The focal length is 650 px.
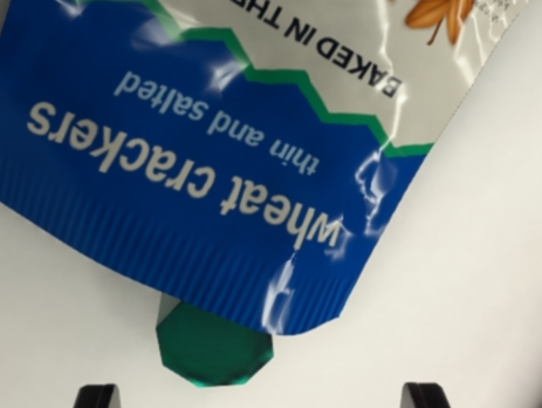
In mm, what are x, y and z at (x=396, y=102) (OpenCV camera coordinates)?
(36, -29, 189)

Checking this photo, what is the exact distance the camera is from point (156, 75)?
7.44 inches

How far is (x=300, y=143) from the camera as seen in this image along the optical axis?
7.58 inches

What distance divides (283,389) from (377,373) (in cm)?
4.0

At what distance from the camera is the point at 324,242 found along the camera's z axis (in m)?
0.192

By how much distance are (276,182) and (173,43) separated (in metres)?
0.050

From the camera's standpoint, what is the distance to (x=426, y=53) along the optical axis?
18.4 centimetres

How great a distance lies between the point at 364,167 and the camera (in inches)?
7.58

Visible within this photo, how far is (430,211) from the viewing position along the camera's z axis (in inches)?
9.55

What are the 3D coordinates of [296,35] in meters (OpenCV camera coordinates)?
(0.007, -0.048, 0.186)

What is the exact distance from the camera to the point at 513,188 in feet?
0.789

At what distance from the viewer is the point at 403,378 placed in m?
0.276

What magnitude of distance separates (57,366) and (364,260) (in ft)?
0.469

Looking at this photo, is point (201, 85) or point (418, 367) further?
point (418, 367)

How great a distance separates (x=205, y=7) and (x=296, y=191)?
0.192 ft

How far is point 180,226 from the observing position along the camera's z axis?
190mm

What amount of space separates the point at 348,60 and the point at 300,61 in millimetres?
14

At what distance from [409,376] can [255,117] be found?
0.471 ft

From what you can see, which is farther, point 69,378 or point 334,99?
point 69,378

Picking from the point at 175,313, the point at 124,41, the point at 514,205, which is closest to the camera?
the point at 124,41

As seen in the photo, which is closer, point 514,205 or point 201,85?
point 201,85

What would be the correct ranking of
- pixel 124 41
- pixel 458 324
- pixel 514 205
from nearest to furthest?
pixel 124 41, pixel 514 205, pixel 458 324

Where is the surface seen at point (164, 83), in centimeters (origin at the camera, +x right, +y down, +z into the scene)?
(-3.1, -3.5, 19.0)
